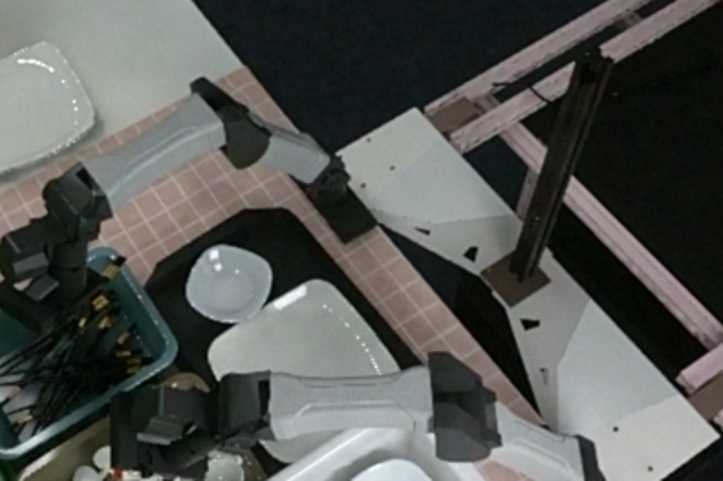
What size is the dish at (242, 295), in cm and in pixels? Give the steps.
True size ~ 12.7 cm
Edges: (192, 272), (267, 297)
Apparent size = sqrt((267 - 192)**2 + (297 - 272)**2) = 79 px
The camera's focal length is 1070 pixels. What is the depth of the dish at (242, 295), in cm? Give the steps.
Distance from the camera = focal length * true size / apparent size = 1070 * 12.7 / 79 = 172.0 cm
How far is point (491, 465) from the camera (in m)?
1.528
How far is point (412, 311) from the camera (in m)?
1.668
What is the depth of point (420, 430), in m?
1.199
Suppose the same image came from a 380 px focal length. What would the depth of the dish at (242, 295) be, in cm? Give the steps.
Distance from the camera = focal length * true size / apparent size = 380 * 12.7 / 79 = 61.1 cm
